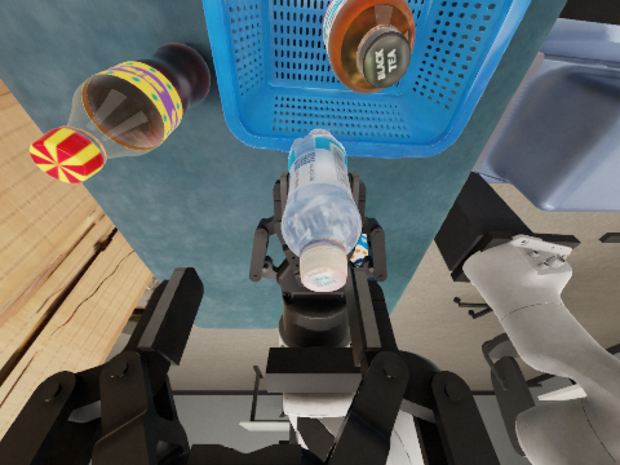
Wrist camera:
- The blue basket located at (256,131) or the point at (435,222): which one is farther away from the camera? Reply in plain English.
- The point at (435,222) sits farther back.
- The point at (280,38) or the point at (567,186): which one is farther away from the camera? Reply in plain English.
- The point at (567,186) sits farther back.
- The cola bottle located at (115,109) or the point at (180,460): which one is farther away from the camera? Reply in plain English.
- The cola bottle located at (115,109) sits farther back.
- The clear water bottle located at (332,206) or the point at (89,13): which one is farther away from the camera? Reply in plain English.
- The point at (89,13) sits farther back.
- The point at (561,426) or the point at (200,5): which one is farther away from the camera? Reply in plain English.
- The point at (561,426) sits farther back.
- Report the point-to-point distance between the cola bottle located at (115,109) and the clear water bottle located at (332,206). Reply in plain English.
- Best guess: 0.174 m.
